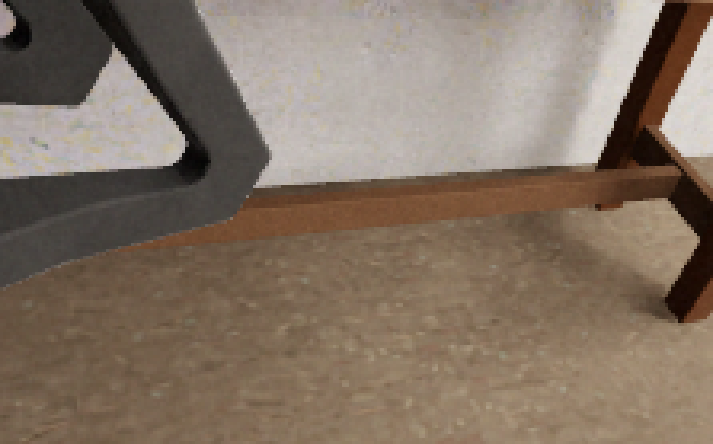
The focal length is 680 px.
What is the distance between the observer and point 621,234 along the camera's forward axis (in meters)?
1.077

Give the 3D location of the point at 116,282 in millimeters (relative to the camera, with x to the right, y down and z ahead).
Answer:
(-300, 84, 907)

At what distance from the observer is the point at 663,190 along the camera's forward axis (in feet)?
3.101

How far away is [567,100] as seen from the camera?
1.118 m

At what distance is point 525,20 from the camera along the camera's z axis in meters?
1.005

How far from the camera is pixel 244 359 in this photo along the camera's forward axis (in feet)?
2.713

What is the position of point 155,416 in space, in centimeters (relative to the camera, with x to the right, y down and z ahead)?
(-22.0, 21.9, 75.7)

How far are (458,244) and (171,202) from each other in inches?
36.82

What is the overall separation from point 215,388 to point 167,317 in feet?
0.412

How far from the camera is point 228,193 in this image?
11.7 centimetres

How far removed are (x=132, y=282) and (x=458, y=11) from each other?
566 mm

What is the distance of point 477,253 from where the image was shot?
3.312ft

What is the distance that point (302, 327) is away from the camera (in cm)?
87.2

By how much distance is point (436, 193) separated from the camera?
843 mm

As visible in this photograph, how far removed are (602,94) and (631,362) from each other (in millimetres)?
478

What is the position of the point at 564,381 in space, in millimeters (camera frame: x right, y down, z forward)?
(271, 208, 834)
